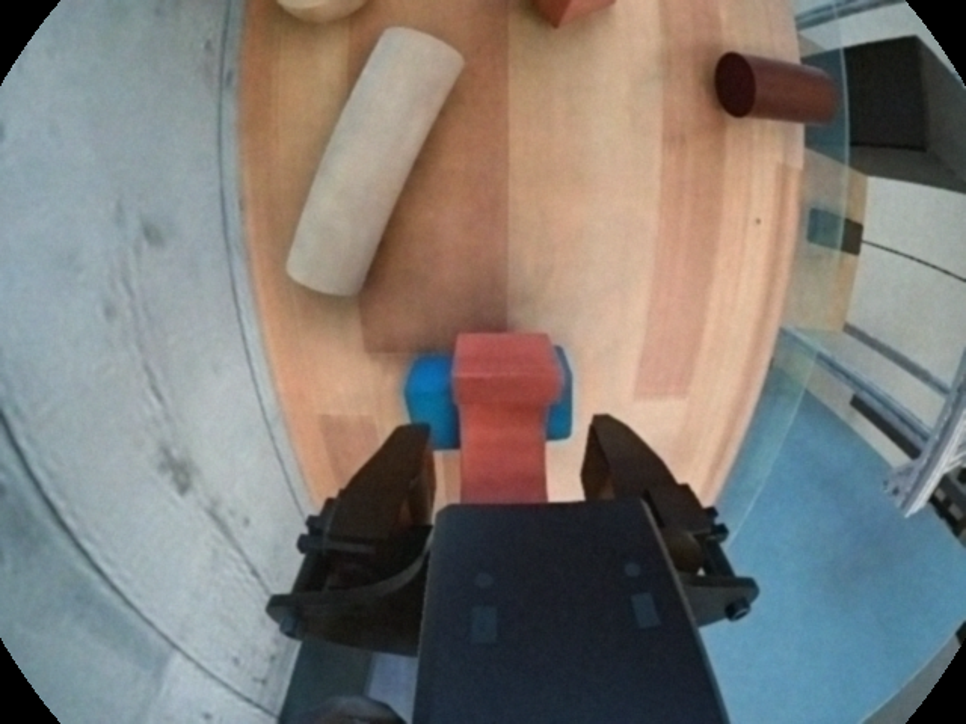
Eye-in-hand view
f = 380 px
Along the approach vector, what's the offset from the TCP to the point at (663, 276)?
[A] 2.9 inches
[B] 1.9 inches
[B]
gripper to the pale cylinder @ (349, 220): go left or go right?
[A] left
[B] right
[A]
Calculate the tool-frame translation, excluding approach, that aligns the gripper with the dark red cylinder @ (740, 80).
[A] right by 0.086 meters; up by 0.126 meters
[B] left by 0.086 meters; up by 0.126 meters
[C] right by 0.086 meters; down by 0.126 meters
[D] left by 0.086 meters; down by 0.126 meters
[A]
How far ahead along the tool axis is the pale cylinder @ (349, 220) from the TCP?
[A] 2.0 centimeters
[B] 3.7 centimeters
[A]
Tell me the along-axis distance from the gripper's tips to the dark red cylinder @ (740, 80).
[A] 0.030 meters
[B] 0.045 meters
[A]
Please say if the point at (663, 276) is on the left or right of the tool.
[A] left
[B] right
[B]
